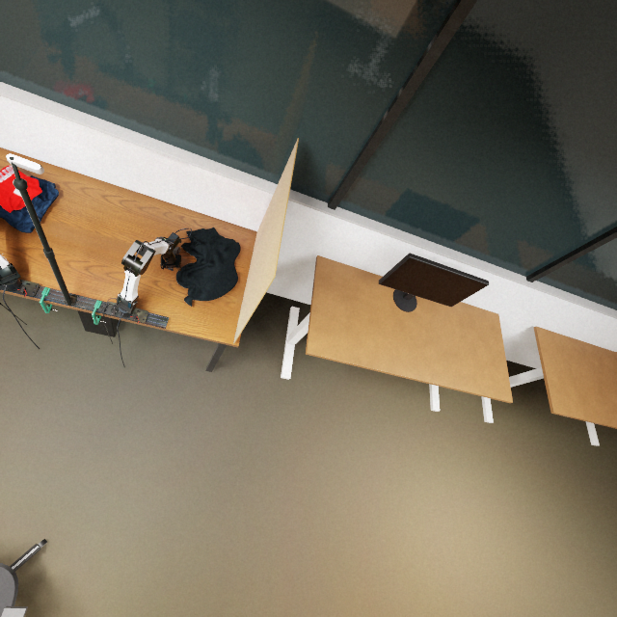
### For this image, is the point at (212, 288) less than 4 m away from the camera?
Yes

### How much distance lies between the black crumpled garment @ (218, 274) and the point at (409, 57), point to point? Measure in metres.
1.41 m

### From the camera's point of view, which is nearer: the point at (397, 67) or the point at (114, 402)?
The point at (397, 67)

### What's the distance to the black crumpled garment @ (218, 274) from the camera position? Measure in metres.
2.16 m

